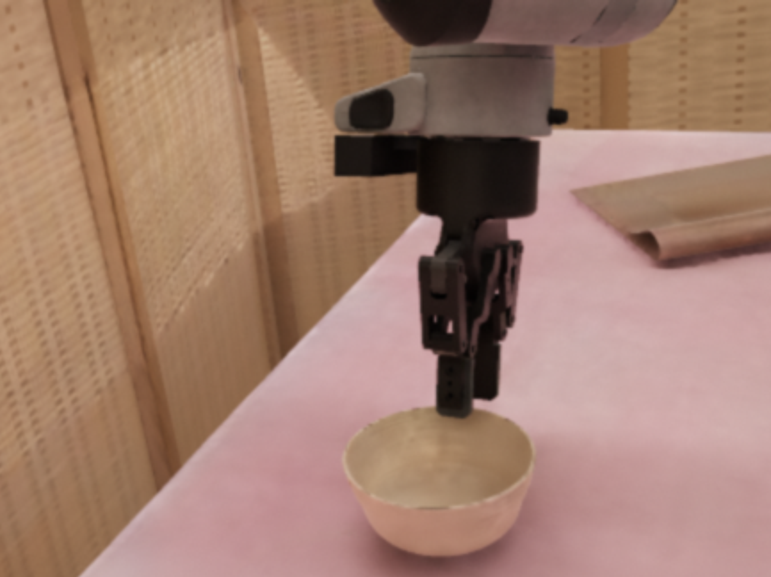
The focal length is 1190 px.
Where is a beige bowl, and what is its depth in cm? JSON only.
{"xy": [426, 492], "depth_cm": 77.2}
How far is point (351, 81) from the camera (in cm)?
164.0
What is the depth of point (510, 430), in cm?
74.7
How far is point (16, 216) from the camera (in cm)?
110.0
